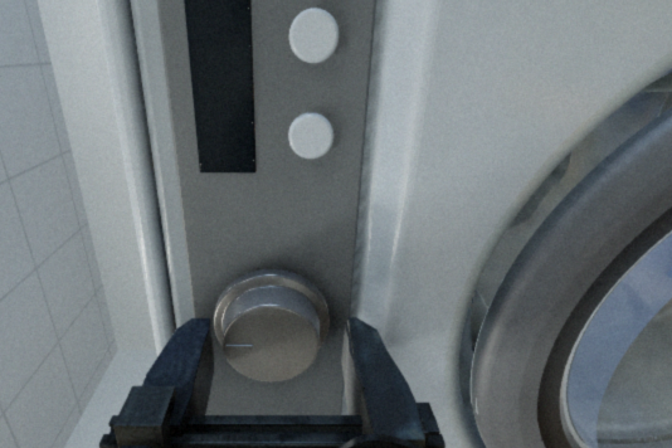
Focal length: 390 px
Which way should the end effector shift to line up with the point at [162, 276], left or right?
Hmm, left.
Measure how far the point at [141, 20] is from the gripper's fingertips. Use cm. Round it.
My estimate: 12 cm.
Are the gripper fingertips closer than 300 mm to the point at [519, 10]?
Yes.
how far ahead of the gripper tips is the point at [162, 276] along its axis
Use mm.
17 mm forward.
